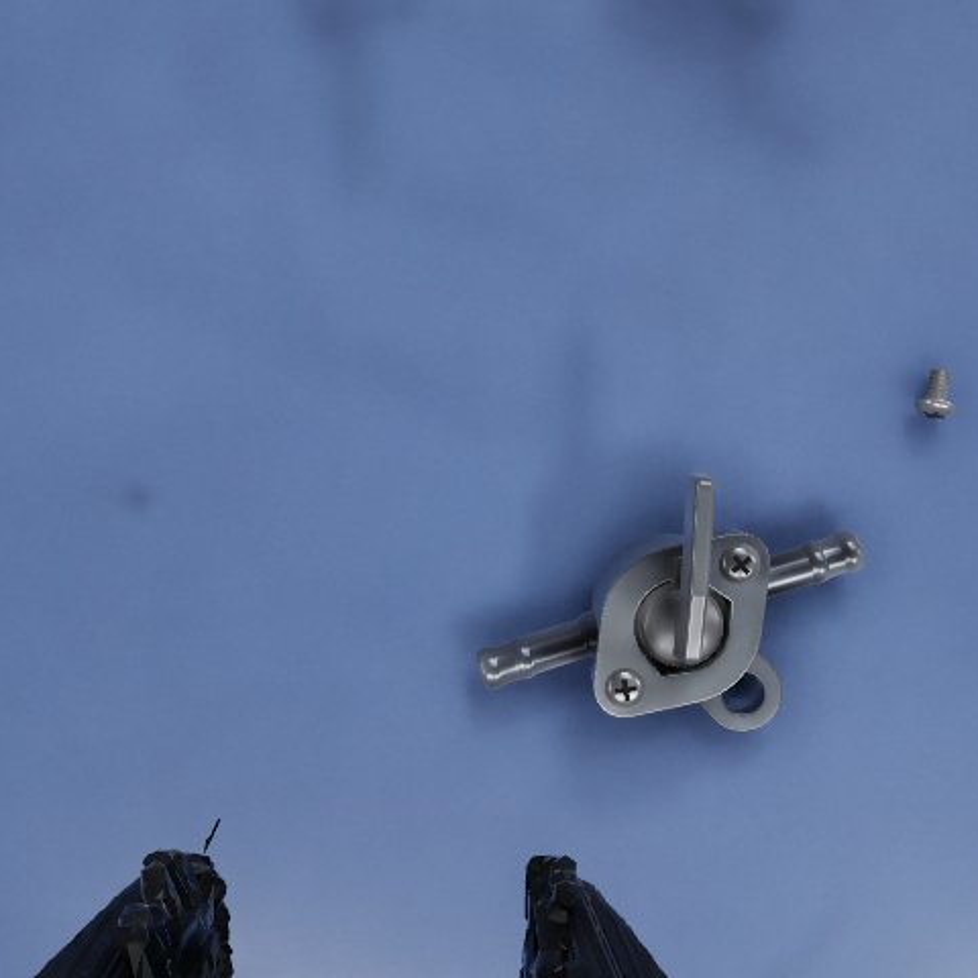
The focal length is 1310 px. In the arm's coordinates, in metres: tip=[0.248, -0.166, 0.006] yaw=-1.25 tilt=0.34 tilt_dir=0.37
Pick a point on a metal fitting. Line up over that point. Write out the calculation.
Metal fitting: pixel (661, 593)
Going straight down, the gripper lands at: (405, 631)
Error right in the image ≈ 0.033 m
Error up in the image ≈ 0.011 m
Image right, in the arm's axes = (cos(yaw), sin(yaw)) = (cos(-1.25), sin(-1.25)) = (0.315, -0.949)
Image up, in the arm's axes = (-sin(yaw), cos(yaw)) = (0.949, 0.315)
Move = error right * image right + error up * image up = 0.033 * (0.315, -0.949) + 0.011 * (0.949, 0.315) = (0.021, -0.028) m
Target = tip + move = (0.248, -0.166) + (0.021, -0.028) = (0.269, -0.194) m
Distance to move = sqrt(0.021^2 + (-0.028)^2) = 0.035 m
Already lined up (within 0.02 m)? 0.035 >= 0.02, so no
